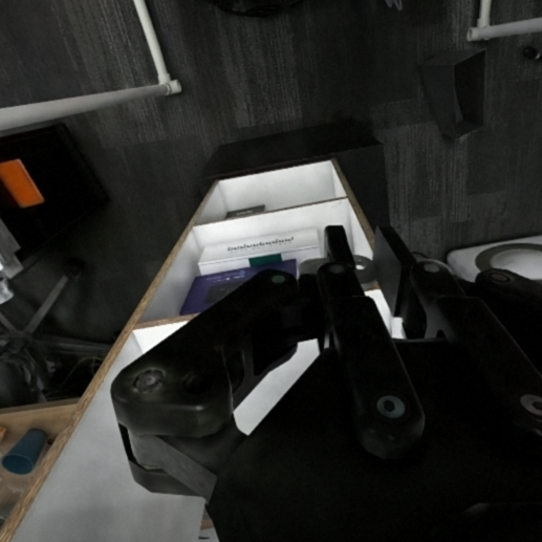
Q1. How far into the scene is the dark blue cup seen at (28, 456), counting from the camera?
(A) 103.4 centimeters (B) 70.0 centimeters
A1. A

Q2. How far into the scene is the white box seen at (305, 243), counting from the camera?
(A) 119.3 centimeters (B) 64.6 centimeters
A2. B

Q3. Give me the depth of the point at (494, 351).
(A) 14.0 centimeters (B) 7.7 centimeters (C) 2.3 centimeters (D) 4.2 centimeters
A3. B

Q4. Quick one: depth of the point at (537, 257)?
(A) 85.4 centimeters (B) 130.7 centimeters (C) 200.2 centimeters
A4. B

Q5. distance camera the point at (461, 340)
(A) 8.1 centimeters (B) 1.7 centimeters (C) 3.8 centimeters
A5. A

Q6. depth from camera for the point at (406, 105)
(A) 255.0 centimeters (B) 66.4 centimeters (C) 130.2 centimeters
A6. C

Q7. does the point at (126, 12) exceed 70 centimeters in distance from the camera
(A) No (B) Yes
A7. B

